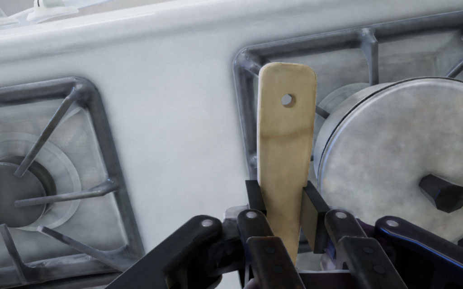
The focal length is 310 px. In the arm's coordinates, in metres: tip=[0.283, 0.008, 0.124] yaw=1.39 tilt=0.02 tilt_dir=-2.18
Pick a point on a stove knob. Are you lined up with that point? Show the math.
Stove knob: pixel (46, 6)
Where the gripper would land: (253, 131)
Gap right in the picture ≈ -0.228 m
Gap up in the picture ≈ 0.124 m
Picture right, in the arm's axes = (cos(yaw), sin(yaw)) = (cos(1.39), sin(1.39)) = (0.180, 0.984)
Picture up, in the arm's axes = (-sin(yaw), cos(yaw)) = (-0.984, 0.180)
Move = gap right · picture right + gap up · picture up = -0.228 · (0.180, 0.984) + 0.124 · (-0.984, 0.180) = (-0.163, -0.202) m
Goal = tip + move = (0.283, 0.008) + (-0.163, -0.202) = (0.120, -0.194) m
Length of the move = √((-0.163)² + (-0.202)²) = 0.260 m
Lined up (within 0.02 m)? 0.260 ≥ 0.02, so no
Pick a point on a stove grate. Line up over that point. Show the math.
Stove grate: pixel (281, 49)
Where the gripper would land: (253, 131)
Gap right in the picture ≈ 0.024 m
Gap up in the picture ≈ 0.083 m
Picture right, in the arm's axes = (cos(yaw), sin(yaw)) = (cos(1.39), sin(1.39)) = (0.180, 0.984)
Picture up, in the arm's axes = (-sin(yaw), cos(yaw)) = (-0.984, 0.180)
Move = gap right · picture right + gap up · picture up = 0.024 · (0.180, 0.984) + 0.083 · (-0.984, 0.180) = (-0.077, 0.039) m
Goal = tip + move = (0.283, 0.008) + (-0.077, 0.039) = (0.206, 0.047) m
Length of the move = √((-0.077)² + 0.039²) = 0.086 m
Lined up before the move (within 0.02 m)? 0.086 ≥ 0.02, so no
